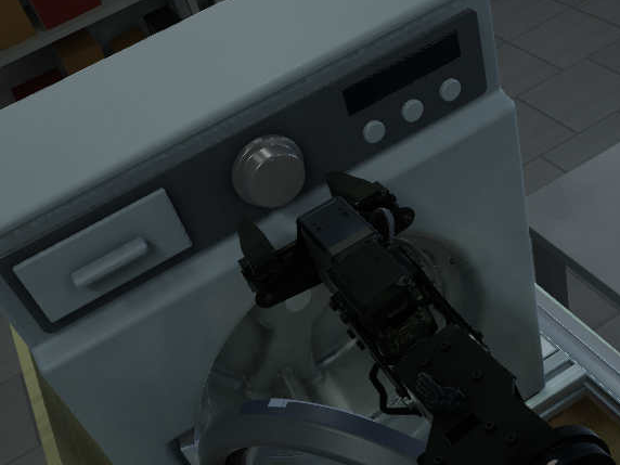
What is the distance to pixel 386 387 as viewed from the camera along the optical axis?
747mm

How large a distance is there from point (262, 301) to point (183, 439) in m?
0.21

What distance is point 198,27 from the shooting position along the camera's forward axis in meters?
0.56

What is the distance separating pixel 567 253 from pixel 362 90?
2.189ft

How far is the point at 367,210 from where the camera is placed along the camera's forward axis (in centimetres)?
44.2

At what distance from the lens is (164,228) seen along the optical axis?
1.615 feet

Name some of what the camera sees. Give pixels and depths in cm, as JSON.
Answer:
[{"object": "washing machine soap drawer", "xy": [72, 267], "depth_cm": 47.6}, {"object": "washing machine dial", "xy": [258, 181], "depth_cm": 48.9}]

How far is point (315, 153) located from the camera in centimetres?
52.3

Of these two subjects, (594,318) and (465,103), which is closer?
(465,103)

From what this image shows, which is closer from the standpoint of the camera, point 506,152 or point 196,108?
point 196,108

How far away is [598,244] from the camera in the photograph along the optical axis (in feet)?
3.55

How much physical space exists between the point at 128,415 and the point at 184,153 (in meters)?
0.19

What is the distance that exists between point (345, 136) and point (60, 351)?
23.3 centimetres

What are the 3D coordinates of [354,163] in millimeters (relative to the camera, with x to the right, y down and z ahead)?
(31, -48, 542)

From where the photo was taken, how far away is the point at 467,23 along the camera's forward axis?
525mm

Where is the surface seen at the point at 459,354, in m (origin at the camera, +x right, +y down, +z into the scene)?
(0.064, 0.053, 0.337)

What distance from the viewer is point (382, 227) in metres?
0.44

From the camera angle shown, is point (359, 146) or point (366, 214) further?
point (359, 146)
